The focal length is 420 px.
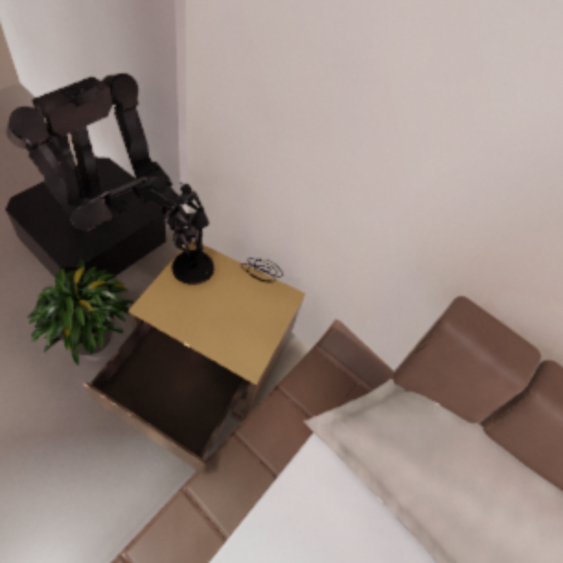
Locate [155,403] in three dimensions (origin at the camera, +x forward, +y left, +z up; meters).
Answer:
(1.380, 0.442, -0.402)

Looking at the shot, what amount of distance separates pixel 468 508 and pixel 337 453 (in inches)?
12.01

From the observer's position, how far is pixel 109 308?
59.38 inches

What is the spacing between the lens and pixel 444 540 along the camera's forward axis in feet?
3.618

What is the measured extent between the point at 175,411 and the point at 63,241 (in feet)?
3.046

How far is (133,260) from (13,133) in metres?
0.850

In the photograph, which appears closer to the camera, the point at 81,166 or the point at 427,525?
the point at 427,525

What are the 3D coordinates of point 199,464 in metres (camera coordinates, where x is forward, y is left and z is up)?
(1.239, 0.259, -0.522)

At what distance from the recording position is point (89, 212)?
4.437 ft

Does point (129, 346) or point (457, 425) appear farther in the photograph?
point (129, 346)

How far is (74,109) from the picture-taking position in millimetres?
1325

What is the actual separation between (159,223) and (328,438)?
48.31 inches

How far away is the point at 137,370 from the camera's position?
143.0 centimetres

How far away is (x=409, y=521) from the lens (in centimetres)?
116.6

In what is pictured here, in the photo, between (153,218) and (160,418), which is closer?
(160,418)

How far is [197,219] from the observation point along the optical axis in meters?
1.370

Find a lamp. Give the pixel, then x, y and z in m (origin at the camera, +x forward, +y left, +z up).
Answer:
(190,273), at (1.523, 0.362, 0.037)

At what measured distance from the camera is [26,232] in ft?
5.610
